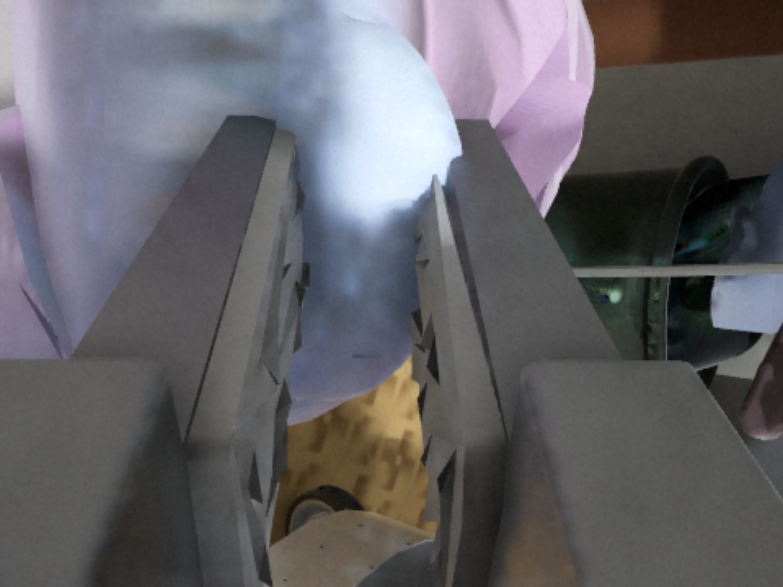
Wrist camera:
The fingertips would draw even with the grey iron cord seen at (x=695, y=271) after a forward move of 24 centimetres.
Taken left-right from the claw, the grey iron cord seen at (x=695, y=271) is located 16 centimetres right.
